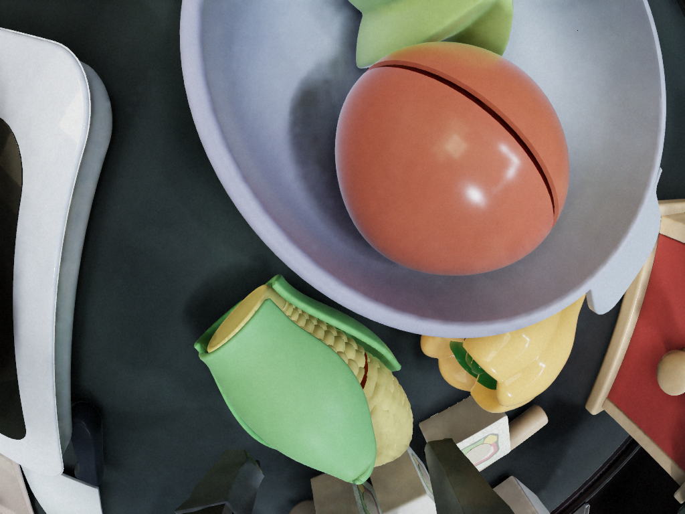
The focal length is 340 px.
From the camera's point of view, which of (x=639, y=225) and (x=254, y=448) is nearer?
(x=639, y=225)

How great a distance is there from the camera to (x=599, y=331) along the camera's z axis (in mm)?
160

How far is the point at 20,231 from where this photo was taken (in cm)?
5.5

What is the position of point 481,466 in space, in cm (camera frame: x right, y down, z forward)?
(7.1, 10.7, 14.2)

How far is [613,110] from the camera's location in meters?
0.08

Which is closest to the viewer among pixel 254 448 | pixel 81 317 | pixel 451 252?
pixel 451 252

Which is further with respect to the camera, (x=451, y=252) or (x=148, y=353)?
(x=148, y=353)

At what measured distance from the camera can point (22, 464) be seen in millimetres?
76

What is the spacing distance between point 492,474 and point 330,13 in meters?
0.27

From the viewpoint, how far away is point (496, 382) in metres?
0.10

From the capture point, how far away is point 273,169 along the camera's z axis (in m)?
0.07

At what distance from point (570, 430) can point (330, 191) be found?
0.838ft

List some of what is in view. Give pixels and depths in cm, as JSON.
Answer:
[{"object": "red toy tomato", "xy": [443, 170], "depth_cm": 4.9}, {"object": "green toy corn cob", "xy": [316, 372], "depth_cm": 7.9}]

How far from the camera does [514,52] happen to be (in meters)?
0.09

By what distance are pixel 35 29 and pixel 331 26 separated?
0.10 m

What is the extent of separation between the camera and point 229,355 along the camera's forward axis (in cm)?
7.9

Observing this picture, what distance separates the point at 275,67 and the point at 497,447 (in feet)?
0.59

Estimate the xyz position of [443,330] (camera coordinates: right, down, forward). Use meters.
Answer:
(0.020, 0.014, 0.063)
